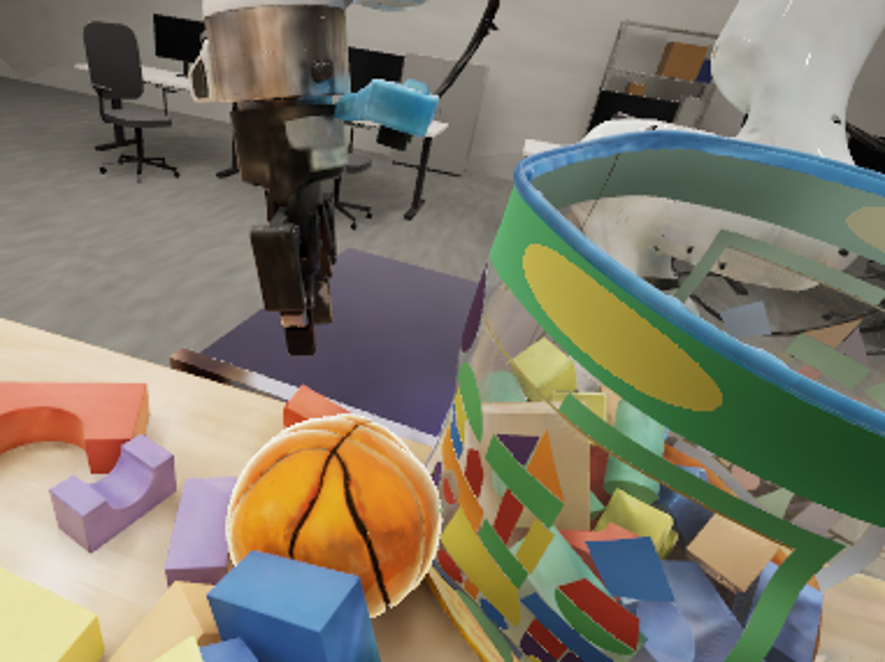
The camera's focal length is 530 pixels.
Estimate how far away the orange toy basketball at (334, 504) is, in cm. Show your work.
Real size ≈ 13.0 cm
Edge pixels: (243, 470), (438, 544)
Apparent size = √((438 - 243)² + (544 - 470)²) = 209 px
Depth = focal length × real size / apparent size = 530 × 13.0 / 209 = 33.0 cm
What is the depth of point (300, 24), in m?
0.305
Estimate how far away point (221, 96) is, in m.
0.333
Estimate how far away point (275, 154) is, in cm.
33.6
